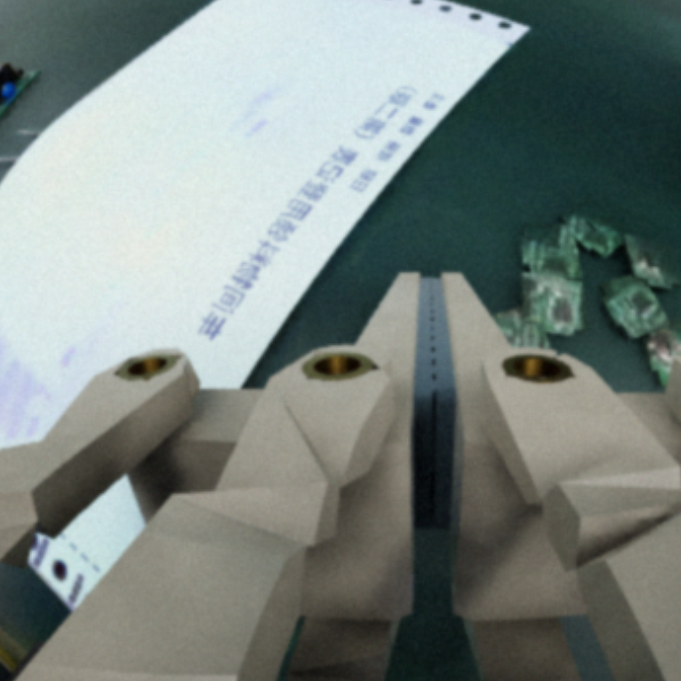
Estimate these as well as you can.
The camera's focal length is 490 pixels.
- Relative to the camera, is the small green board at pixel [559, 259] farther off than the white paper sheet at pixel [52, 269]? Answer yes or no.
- no
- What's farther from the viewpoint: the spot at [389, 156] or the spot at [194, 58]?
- the spot at [194, 58]
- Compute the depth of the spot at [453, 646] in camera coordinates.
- 8.3 centimetres
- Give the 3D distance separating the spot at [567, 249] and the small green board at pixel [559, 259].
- 0.4 centimetres
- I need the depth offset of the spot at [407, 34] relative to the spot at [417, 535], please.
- 6.0 centimetres
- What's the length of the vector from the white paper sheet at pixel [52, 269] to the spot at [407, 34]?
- 14.2 centimetres
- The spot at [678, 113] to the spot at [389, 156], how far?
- 10.5 centimetres
